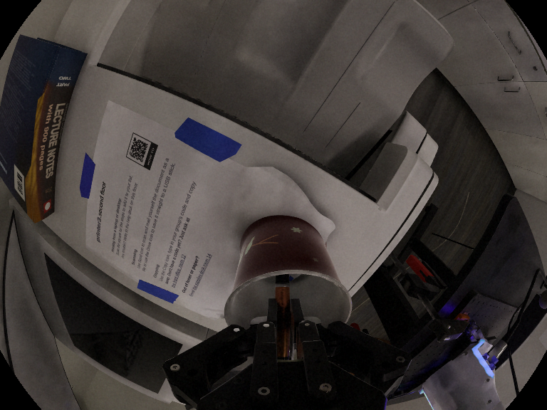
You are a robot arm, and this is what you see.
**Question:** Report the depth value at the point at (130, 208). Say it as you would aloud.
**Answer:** Eight inches.

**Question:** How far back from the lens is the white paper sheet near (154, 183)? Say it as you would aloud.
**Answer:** Eight inches.

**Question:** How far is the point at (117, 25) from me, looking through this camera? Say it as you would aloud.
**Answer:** Five inches.

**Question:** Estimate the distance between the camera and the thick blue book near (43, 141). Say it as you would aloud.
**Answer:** Five inches.

